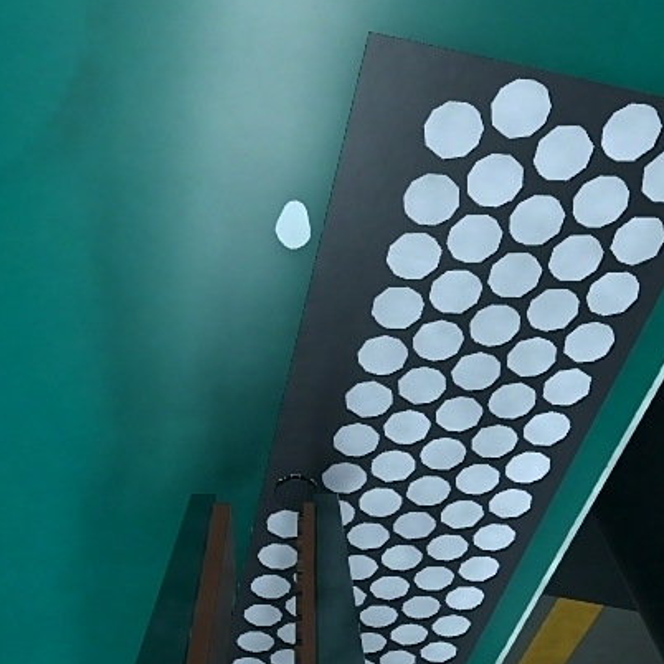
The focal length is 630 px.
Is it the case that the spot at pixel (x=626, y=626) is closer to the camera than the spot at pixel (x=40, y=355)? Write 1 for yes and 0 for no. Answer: 0
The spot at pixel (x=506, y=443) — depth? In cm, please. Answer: Close to 13.9 centimetres.
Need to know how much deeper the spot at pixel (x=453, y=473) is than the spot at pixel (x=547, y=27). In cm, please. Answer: 4.9 centimetres behind.
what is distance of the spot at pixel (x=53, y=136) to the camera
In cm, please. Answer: Roughly 10.1 centimetres.
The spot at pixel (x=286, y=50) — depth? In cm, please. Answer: About 9.4 centimetres from the camera.
